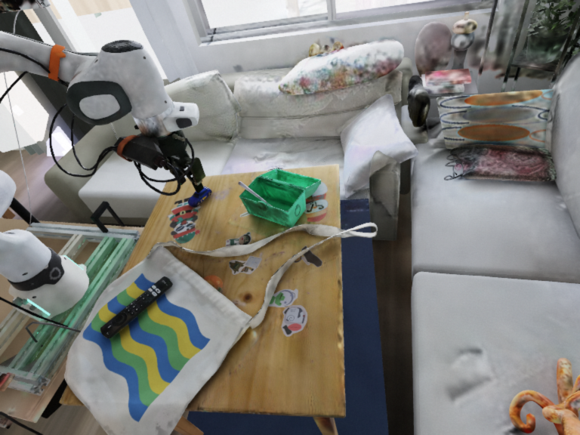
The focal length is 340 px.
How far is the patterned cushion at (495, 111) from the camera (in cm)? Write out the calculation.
Real size ≈ 23.5 cm
Edges: (494, 92), (497, 144)
Apparent size = √((497 − 494)² + (144 − 92)²) = 52 px
Depth = focal length × real size / apparent size = 340 × 23.5 / 52 = 153.7 cm
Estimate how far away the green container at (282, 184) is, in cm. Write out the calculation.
Real size ≈ 14.6 cm
Edges: (249, 184), (305, 203)
Apparent size = √((305 − 249)² + (203 − 184)²) = 59 px
Depth = focal length × real size / apparent size = 340 × 14.6 / 59 = 84.1 cm
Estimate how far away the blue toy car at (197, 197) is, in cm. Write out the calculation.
Real size ≈ 6.8 cm
Edges: (189, 205), (208, 188)
Apparent size = √((208 − 189)² + (205 − 188)²) = 25 px
Depth = focal length × real size / apparent size = 340 × 6.8 / 25 = 92.5 cm
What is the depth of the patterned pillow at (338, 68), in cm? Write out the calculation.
Real size ≈ 67.1 cm
Edges: (280, 82), (403, 54)
Apparent size = √((403 − 280)² + (82 − 54)²) = 126 px
Depth = focal length × real size / apparent size = 340 × 67.1 / 126 = 181.1 cm
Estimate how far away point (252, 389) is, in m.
0.56
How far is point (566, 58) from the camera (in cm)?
167.0
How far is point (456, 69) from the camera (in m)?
1.94
